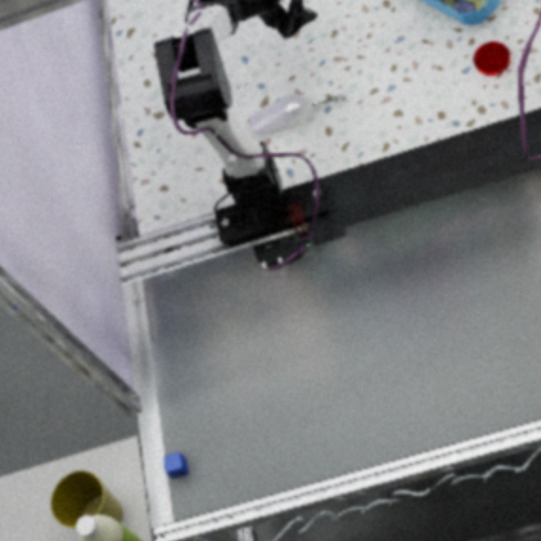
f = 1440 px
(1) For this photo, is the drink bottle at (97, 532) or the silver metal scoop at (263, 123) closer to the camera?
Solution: the drink bottle
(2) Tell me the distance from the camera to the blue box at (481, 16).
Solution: 2.53 m
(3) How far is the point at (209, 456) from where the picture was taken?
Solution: 2.35 m
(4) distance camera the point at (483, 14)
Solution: 2.53 m
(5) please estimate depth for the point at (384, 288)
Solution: 2.39 m
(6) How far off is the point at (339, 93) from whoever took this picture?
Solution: 2.59 m
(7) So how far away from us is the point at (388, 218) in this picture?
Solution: 2.44 m
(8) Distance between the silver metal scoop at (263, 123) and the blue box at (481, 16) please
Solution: 0.43 m
